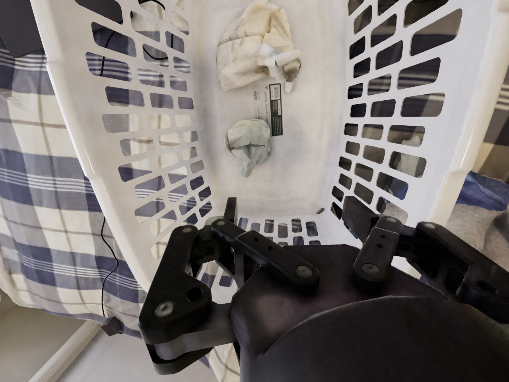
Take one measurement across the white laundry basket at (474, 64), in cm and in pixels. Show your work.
Real span ≈ 42.2 cm
Edge pixels: (73, 146), (481, 146)
Span in pixels = 481 − 73 = 408 px
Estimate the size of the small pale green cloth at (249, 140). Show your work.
Real span ≈ 10.1 cm
Edge pixels: (240, 121), (260, 163)
Span in pixels = √((260 − 240)² + (163 − 121)²) = 47 px
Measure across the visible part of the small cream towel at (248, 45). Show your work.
Real span ≈ 13.5 cm
Edge pixels: (217, 44), (295, 47)
Span in pixels = √((295 − 217)² + (47 − 44)²) = 78 px
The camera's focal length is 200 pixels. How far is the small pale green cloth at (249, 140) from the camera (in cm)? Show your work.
Distance from the camera = focal length × real span / span in pixels = 200 × 10.1 / 47 = 43.0 cm
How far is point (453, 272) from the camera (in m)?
0.097
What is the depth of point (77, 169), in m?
0.548
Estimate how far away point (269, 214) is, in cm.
50.7
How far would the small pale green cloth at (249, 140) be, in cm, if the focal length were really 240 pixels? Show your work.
Distance from the camera = focal length × real span / span in pixels = 240 × 10.1 / 47 = 51.6 cm
